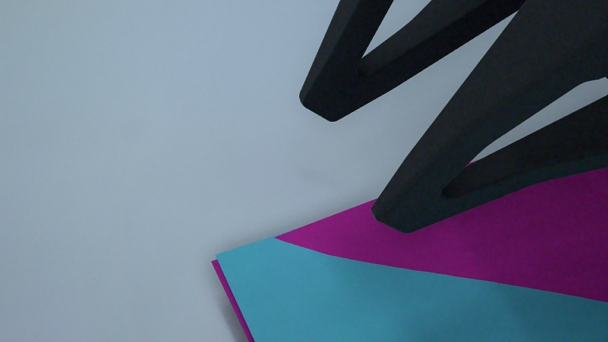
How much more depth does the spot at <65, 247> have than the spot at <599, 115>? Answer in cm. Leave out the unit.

5.6

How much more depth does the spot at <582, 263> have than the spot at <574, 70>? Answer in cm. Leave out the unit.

7.3

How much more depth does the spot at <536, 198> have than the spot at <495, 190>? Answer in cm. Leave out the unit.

4.3

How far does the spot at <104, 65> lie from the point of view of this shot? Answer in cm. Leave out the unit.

34.5

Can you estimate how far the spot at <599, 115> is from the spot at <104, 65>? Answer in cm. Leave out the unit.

16.5

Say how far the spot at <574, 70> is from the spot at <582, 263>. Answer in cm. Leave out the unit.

8.7

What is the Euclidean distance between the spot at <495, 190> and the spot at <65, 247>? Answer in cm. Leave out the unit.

12.4

